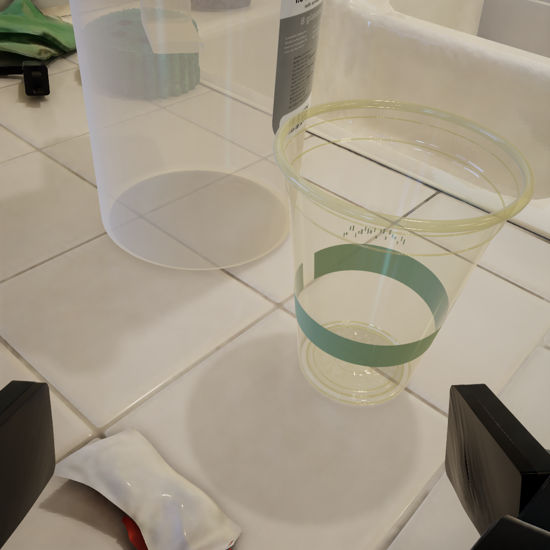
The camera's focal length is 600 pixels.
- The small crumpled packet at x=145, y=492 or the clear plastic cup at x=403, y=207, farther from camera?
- The clear plastic cup
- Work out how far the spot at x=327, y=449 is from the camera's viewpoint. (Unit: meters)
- Roughly 0.246 m
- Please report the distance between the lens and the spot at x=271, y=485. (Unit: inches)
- Roughly 9.1 in
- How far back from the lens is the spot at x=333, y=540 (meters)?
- Roughly 0.217 m
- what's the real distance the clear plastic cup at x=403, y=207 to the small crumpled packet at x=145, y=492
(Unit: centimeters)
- Roughly 15.9 cm
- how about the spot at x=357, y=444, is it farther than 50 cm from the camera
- No
